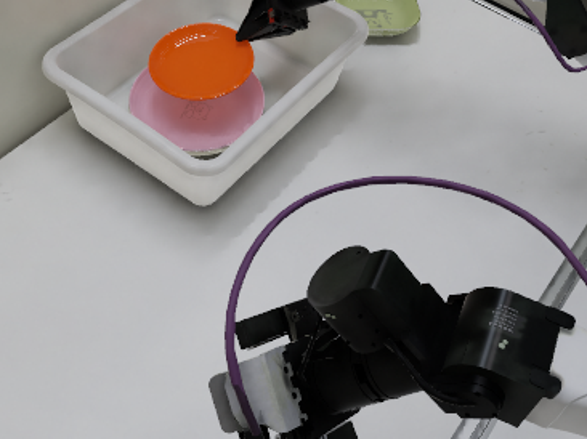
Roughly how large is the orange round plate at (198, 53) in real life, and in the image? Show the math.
Physical size ≈ 15.1 cm
Edge pixels: (150, 74), (251, 49)
Size in the image = √((251 − 150)² + (74 − 49)²) = 104 px
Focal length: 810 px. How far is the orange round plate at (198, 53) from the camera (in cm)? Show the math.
Distance = focal length × physical size ÷ size in the image = 810 × 15.1 ÷ 104 = 117.6 cm
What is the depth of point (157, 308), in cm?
101.1
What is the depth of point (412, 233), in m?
1.13
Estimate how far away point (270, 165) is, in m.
1.18
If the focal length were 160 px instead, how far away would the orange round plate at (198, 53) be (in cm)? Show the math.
Distance = focal length × physical size ÷ size in the image = 160 × 15.1 ÷ 104 = 23.2 cm
